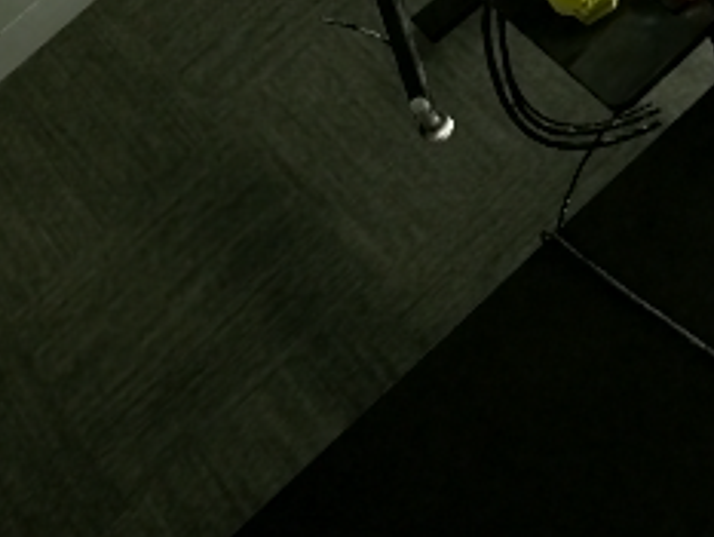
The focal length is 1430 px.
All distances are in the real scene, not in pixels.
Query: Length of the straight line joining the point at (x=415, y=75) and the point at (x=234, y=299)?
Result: 1.56 metres
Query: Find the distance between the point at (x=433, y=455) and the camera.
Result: 1.73 metres
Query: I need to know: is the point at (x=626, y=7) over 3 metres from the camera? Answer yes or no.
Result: No
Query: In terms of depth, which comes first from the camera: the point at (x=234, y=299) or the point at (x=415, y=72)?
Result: The point at (x=415, y=72)
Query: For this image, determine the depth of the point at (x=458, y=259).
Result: 2.76 metres
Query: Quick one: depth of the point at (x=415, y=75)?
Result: 1.46 metres
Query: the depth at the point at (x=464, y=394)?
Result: 1.75 metres
